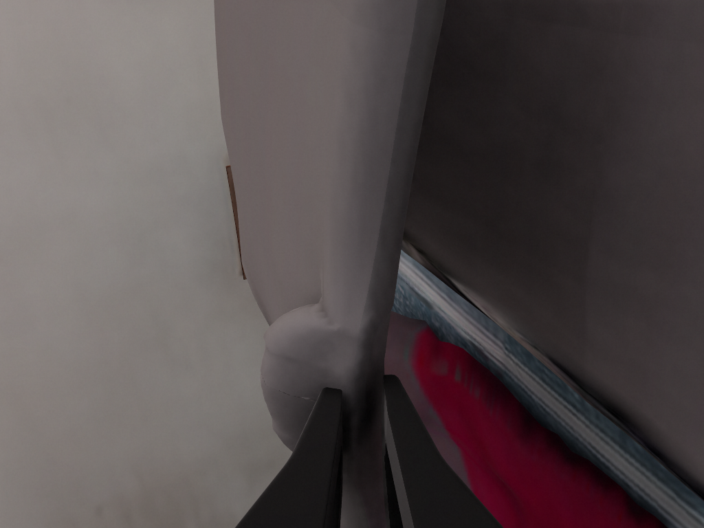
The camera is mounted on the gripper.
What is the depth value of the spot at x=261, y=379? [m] 0.131 m
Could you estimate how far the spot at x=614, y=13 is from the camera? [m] 0.139 m
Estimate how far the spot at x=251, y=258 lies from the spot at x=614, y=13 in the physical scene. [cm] 15.0 cm
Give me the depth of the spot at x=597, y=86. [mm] 150 mm
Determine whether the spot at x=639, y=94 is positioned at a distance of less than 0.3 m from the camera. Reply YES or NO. YES
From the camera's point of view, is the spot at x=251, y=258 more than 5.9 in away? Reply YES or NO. YES
